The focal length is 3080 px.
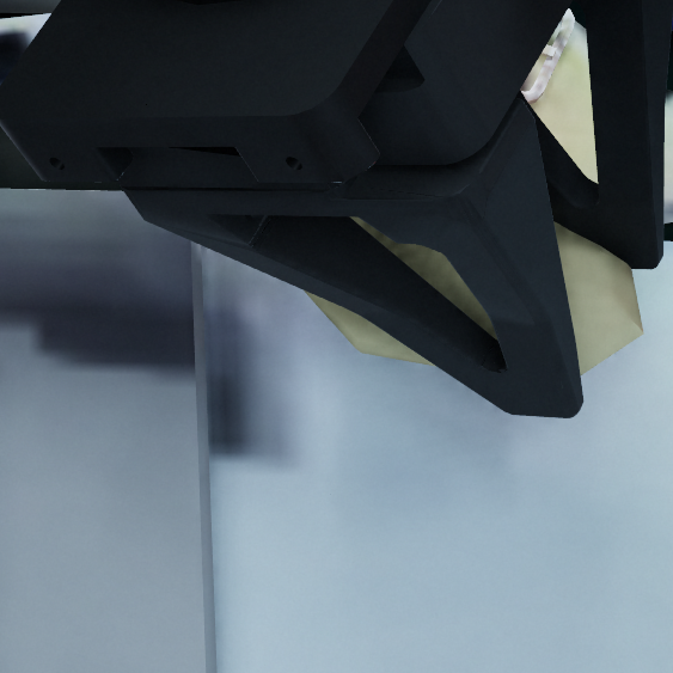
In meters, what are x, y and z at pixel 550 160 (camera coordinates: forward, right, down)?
(0.511, 0.035, -0.029)

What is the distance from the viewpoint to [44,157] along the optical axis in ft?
1.47

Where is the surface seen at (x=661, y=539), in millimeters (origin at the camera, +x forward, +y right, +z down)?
(536, 57, 35)

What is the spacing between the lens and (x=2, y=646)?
0.50 meters

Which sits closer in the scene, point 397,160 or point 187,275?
point 397,160

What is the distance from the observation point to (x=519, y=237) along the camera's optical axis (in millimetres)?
449

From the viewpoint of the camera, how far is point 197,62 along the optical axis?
1.409ft

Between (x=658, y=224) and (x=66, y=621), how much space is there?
11.7cm

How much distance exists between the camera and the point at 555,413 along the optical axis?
1.634 ft

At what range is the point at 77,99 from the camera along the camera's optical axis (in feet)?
1.44

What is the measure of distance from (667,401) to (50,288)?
112 millimetres

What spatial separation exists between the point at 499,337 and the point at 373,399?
0.07 meters

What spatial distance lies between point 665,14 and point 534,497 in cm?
9.8

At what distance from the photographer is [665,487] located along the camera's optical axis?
54.2 cm

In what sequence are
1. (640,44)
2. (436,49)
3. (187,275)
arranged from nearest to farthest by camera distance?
(436,49)
(640,44)
(187,275)

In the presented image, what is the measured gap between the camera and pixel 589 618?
1.726 ft

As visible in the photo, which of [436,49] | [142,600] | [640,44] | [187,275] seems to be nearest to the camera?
[436,49]

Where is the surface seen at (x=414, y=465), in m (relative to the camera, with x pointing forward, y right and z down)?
(0.538, 0.014, 0.023)

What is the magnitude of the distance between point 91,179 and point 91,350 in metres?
0.09

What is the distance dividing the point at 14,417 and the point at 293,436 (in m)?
0.05

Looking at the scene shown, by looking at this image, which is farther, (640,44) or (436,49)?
(640,44)

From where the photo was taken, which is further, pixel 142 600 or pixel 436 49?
pixel 142 600

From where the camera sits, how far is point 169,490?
1.710ft
